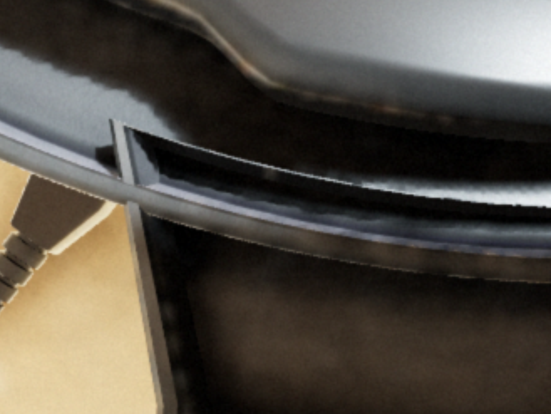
For this photo, is the cooker plug at [71, 213] or pixel [143, 292] closer to the camera? pixel [143, 292]
Measure the cooker plug at [71, 213] to pixel [257, 57], straight line. Answer in inches. approx. 8.6in
How far off is pixel [464, 294] from pixel [143, 292], in inches? approx. 1.2in
Let me know whether pixel [257, 57] is farther from the camera than 2in. Yes or no? yes
Depth-wise, pixel [47, 233] or pixel [206, 61]: which comes first? pixel [206, 61]
Estimate the true distance between pixel [339, 67] and pixel [206, 61]. Answer in inches. approx. 1.1in
Which of pixel [464, 294] or pixel [339, 67] is the shorter distance from the camera? pixel [339, 67]
